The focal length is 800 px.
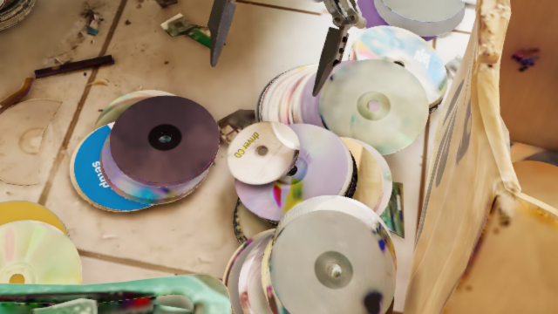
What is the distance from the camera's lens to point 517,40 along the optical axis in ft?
2.65

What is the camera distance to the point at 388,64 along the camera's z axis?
0.90 m

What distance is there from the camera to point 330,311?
70.8cm

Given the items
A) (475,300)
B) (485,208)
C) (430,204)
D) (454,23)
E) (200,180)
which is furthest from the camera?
(454,23)

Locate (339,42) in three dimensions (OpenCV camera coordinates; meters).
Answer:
(0.051, -0.096, 0.670)

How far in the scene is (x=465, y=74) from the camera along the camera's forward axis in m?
0.76

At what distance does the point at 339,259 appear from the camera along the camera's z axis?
73.4cm

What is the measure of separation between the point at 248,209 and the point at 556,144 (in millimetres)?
357

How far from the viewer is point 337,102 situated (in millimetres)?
879

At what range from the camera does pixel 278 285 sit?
0.71 meters

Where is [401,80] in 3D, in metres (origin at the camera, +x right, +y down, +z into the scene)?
(0.136, -0.085, 0.887)

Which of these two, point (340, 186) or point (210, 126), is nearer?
point (340, 186)

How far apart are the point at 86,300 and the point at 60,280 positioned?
0.25 m

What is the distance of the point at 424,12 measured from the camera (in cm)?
102.9

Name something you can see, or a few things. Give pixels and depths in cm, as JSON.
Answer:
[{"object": "dark stick", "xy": [88, 64], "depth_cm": 94.7}, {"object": "small white disc", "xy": [271, 134], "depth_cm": 84.9}]

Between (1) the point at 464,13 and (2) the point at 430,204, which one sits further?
(1) the point at 464,13

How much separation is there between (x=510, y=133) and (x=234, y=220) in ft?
1.08

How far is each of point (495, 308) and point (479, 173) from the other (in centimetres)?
10.3
